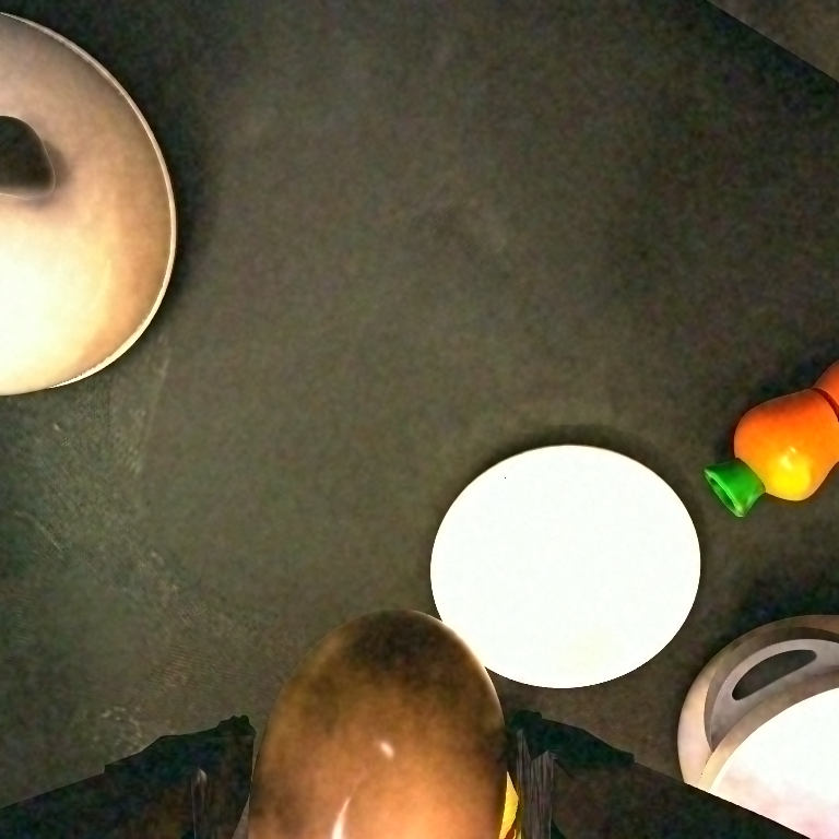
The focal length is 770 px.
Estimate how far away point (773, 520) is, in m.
0.293
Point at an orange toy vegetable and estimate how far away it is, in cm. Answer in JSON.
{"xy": [780, 438], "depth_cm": 25.2}
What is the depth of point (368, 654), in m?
0.116
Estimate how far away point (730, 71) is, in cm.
25.1
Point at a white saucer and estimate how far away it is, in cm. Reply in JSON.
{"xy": [564, 578], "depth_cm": 30.0}
